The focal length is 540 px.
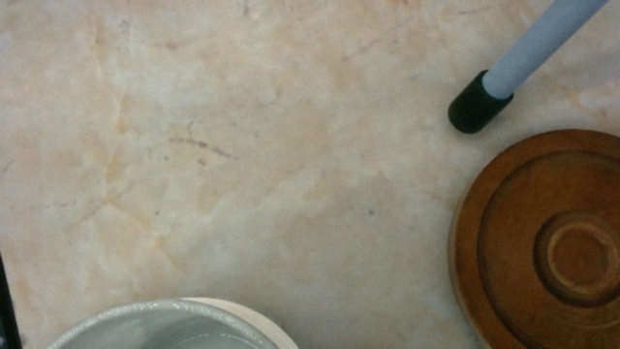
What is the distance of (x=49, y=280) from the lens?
9.12 inches

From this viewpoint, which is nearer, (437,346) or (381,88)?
(437,346)

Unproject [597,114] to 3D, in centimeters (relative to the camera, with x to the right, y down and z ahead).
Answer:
(13.2, -2.7, 24.9)

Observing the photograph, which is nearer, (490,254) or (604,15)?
(490,254)

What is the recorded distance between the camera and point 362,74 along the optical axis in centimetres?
25.3

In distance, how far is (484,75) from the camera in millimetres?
222

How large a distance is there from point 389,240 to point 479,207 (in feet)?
0.13

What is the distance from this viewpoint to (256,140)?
24.6cm

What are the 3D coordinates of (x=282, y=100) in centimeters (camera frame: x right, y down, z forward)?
(-1.3, -3.4, 25.0)

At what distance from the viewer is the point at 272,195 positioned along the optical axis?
0.788ft

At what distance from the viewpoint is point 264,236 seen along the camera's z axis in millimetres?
236

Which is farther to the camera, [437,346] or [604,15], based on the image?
[604,15]

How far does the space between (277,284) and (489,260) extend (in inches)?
3.54

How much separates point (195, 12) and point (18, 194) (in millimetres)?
115

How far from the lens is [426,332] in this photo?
0.749ft

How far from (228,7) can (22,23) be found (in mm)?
97

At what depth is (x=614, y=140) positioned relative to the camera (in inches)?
9.21
